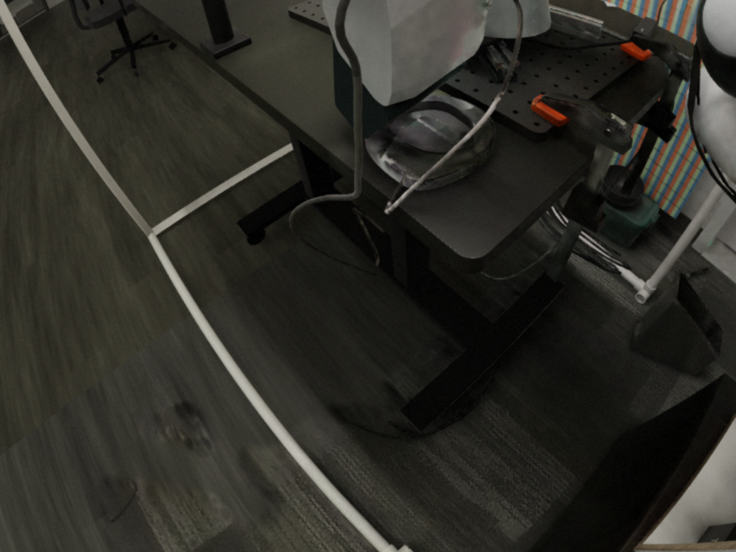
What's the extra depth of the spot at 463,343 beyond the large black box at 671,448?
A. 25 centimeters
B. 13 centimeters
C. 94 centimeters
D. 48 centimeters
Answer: D
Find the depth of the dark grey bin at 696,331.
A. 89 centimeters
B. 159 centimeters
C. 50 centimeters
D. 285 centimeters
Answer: A
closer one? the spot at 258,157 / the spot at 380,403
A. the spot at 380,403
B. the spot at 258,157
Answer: A
